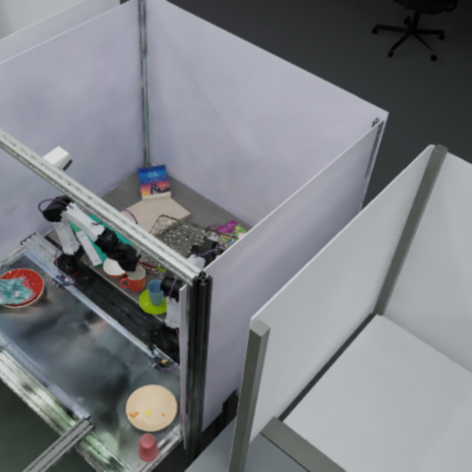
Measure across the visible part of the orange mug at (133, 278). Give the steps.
Real span ≈ 10.9 cm
Edges: (129, 288), (140, 266)
Span in pixels = √((140 − 129)² + (288 − 266)²) = 25 px
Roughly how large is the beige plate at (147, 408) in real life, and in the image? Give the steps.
Real span ≈ 19.7 cm
Edges: (125, 408), (176, 408)
Span in pixels = 176 − 125 = 51 px
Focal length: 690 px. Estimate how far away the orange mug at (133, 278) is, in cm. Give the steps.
Depth = focal length × real span ÷ span in pixels = 690 × 10.9 ÷ 25 = 300.8 cm
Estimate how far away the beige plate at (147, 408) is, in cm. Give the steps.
Depth = focal length × real span ÷ span in pixels = 690 × 19.7 ÷ 51 = 266.5 cm
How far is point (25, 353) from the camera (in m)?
2.827
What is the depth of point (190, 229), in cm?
334.2
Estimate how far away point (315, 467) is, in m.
2.558
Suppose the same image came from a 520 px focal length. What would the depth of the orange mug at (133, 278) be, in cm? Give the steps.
Depth = focal length × real span ÷ span in pixels = 520 × 10.9 ÷ 25 = 226.7 cm
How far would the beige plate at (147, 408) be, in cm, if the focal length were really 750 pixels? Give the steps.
Depth = focal length × real span ÷ span in pixels = 750 × 19.7 ÷ 51 = 289.7 cm
